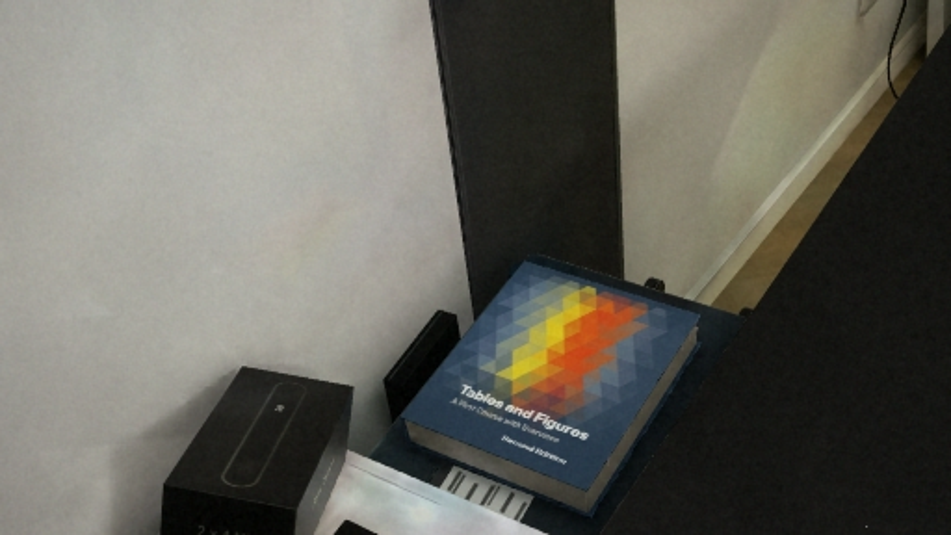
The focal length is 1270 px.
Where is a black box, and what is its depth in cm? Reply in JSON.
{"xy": [277, 482], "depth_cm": 95.0}
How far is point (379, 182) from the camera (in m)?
1.204
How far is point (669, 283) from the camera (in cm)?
188.8
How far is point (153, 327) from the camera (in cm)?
101.7
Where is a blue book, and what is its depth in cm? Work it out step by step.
Position in the image: (524, 389)
Edges: (472, 327), (643, 436)
Span in pixels = √((643 - 472)² + (436 - 327)²) = 203 px
Actual span ≈ 20.5 cm
Distance = focal length × actual span / span in pixels = 1270 × 20.5 / 203 = 128.3 cm
